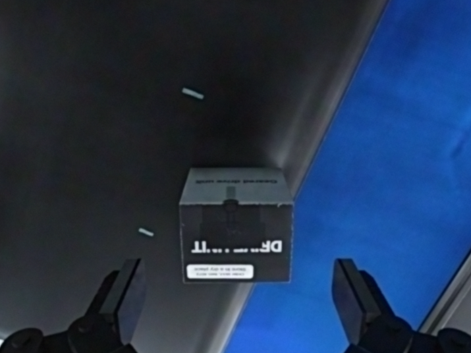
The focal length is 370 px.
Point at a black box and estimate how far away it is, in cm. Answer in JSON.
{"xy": [256, 246], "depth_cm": 18.8}
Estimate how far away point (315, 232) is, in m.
0.337
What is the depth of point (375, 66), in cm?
28.9
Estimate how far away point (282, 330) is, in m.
0.373
